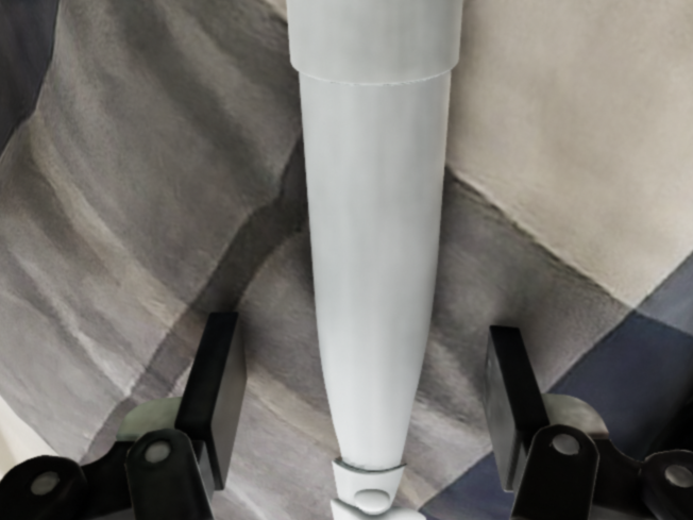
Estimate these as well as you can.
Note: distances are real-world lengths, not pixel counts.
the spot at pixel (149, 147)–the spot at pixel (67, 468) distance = 7.3 cm
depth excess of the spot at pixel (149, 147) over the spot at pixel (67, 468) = 3.7 cm
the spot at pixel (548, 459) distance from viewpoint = 10.6 cm
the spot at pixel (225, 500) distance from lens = 19.1 cm
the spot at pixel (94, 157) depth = 15.2 cm
